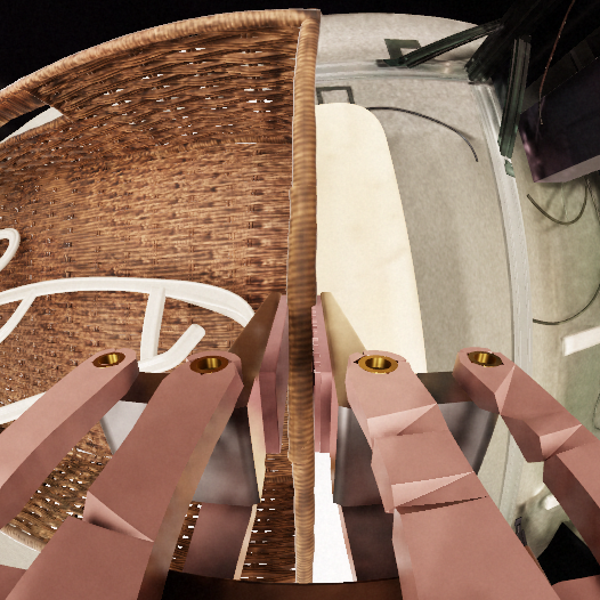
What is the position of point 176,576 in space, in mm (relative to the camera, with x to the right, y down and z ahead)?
(-10, 22, 18)

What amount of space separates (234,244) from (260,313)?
132 mm

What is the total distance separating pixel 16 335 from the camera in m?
0.215

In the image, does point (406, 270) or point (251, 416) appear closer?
point (251, 416)

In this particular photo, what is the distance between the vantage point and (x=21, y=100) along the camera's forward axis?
0.345 feet

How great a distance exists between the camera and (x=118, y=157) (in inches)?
8.27

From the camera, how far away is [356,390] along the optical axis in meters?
0.039

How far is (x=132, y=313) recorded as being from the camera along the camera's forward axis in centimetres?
21.3

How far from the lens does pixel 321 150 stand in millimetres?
264

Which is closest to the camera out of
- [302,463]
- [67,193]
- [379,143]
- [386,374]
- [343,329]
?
[386,374]

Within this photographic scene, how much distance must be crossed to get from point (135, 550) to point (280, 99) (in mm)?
190

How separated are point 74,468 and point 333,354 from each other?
0.276 meters

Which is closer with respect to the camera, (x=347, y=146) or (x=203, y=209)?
(x=203, y=209)

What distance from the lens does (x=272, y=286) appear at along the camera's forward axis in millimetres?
213

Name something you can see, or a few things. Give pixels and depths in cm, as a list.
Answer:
- plastic clothes hanger (192,290): 19.2 cm

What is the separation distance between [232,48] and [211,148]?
0.359 ft

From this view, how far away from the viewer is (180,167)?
210 millimetres

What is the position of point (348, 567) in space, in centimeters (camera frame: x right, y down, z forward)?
(5.0, 28.9, 26.4)
